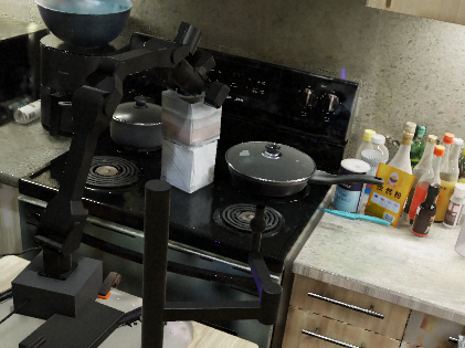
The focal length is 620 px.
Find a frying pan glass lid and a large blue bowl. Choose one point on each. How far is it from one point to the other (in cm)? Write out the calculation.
Frying pan glass lid: at (286, 166), depth ≈ 173.9 cm
Large blue bowl: at (111, 14), depth ≈ 186.0 cm
Offset across the image ≈ 70.2 cm
Depth offset = 186.0 - 173.9 = 12.1 cm
Distance = √(offset across the image² + depth offset²) = √(70.2² + 12.1²) = 71.2 cm
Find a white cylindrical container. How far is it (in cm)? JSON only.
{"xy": [22, 114], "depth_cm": 208.6}
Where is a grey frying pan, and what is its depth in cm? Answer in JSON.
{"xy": [275, 191], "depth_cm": 171.3}
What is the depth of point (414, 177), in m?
1.745
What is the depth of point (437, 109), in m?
1.890
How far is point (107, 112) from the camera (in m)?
1.255
